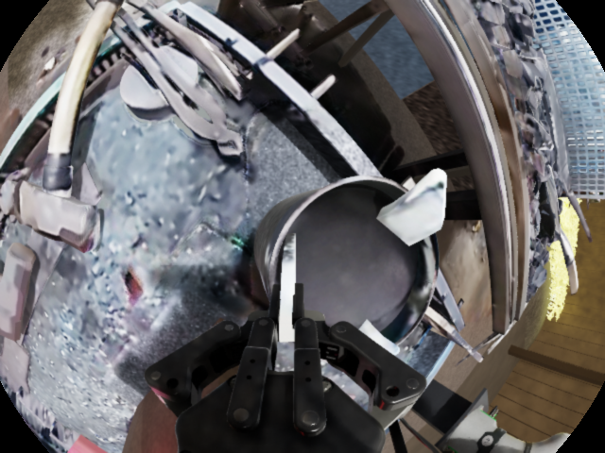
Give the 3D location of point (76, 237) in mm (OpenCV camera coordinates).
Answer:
(-308, 15, 213)

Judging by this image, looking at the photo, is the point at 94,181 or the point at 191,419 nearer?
the point at 191,419

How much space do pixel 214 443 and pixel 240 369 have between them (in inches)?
1.39

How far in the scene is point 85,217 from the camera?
0.727 feet

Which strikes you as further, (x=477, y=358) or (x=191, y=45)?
(x=477, y=358)

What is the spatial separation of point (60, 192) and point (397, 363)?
0.423 meters

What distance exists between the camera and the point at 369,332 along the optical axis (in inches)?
9.53

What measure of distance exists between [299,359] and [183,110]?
0.338 m

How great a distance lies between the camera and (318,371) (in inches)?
3.34

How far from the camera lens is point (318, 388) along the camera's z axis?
7.7cm

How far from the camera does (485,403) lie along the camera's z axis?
0.436 metres

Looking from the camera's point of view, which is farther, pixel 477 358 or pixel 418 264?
pixel 477 358

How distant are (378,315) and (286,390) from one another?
0.702ft

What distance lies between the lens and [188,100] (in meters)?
0.308

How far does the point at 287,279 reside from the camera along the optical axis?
0.154 metres

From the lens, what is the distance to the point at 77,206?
0.698 feet

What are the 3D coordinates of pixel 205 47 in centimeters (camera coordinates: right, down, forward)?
(-15.8, -29.3, 28.1)
